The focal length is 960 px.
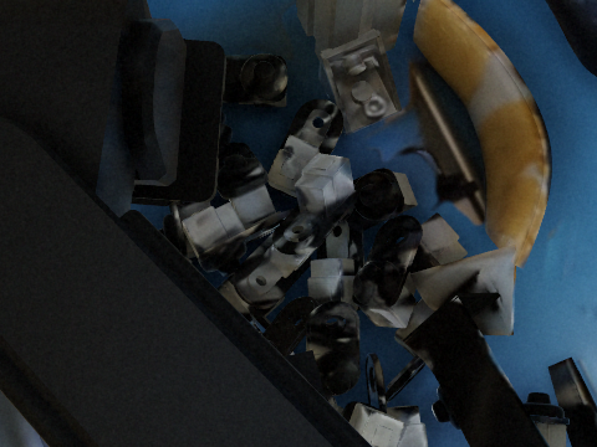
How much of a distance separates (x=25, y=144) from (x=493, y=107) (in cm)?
28.2

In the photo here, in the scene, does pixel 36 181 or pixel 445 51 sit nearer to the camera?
pixel 36 181

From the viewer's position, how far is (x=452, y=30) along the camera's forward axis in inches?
18.43

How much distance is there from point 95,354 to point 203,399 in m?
0.028

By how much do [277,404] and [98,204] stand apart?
6.9 cm

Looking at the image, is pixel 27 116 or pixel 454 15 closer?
pixel 27 116

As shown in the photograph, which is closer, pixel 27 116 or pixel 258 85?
pixel 27 116

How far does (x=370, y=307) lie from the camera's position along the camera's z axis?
1.488 feet

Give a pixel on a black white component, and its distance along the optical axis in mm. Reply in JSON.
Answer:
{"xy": [222, 251], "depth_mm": 451}

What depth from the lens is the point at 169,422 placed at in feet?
0.729

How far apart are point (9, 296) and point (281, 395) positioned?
0.071 meters

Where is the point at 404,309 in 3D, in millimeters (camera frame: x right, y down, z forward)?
(51, 41, 459)

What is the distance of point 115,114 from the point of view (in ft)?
0.905

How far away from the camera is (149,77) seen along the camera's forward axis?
28.4 cm

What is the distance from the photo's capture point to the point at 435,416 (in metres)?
0.463

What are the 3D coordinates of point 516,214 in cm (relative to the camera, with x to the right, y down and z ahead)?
(10.2, -0.4, 45.0)

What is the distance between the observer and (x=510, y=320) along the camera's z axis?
0.437 m

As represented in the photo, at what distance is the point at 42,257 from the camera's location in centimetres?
23.6
